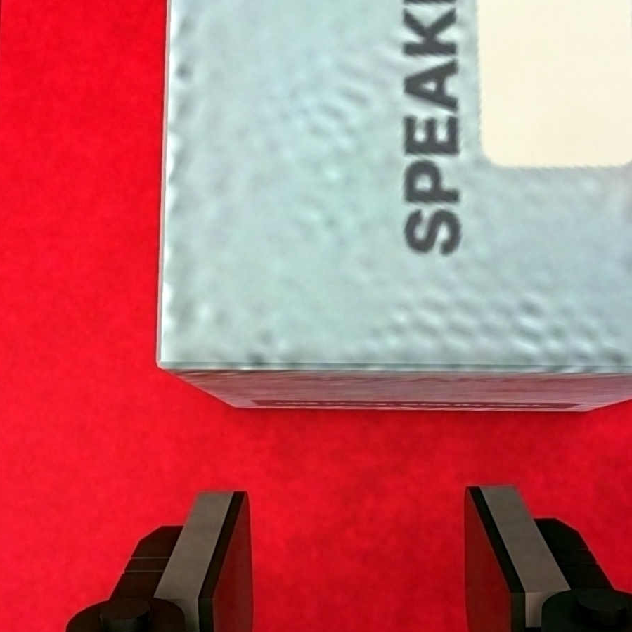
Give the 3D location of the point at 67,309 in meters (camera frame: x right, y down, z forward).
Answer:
(-0.050, -0.001, 0.215)

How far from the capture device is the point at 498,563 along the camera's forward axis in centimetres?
12.5

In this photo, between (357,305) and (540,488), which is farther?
(540,488)

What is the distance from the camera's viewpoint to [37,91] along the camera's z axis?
224 millimetres

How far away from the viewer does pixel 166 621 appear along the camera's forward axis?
110 millimetres

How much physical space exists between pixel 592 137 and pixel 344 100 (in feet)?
0.10

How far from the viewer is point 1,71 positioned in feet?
0.74

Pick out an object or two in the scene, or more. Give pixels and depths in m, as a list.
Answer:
- light blue box (429,109): 0.131 m

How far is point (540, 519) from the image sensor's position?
14.7cm

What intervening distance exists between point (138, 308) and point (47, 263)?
2.1 centimetres

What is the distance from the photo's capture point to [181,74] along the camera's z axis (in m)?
0.13

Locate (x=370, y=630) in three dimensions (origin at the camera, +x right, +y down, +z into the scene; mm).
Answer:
(10, 59, 202)

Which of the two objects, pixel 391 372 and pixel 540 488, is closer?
pixel 391 372

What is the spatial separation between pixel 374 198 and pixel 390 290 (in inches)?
0.45

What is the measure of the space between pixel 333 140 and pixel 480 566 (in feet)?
0.19

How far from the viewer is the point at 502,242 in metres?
0.13

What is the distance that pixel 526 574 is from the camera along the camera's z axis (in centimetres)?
12.1

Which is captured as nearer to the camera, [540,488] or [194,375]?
[194,375]
